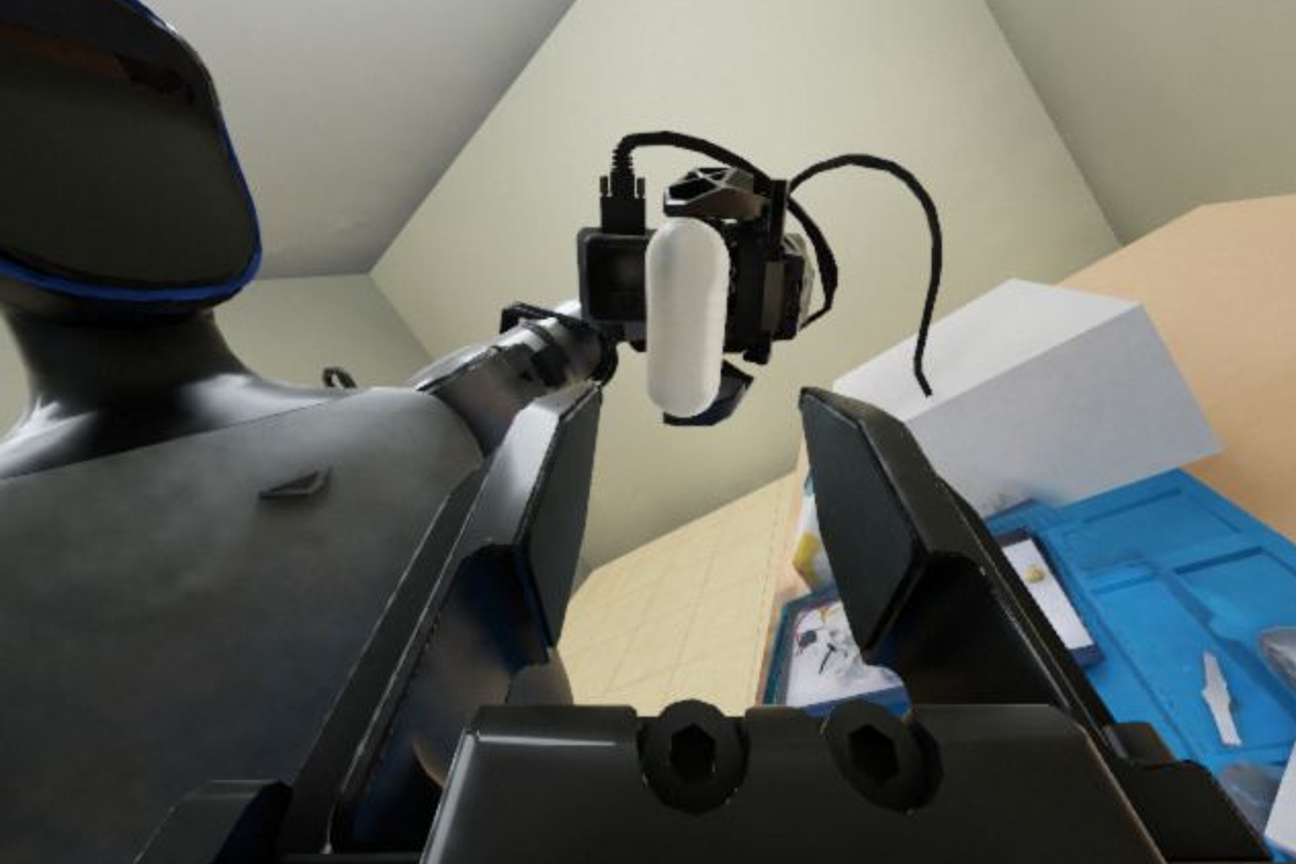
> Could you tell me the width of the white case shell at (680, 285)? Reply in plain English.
2.2 cm
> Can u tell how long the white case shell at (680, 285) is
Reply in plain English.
5.7 cm or so.
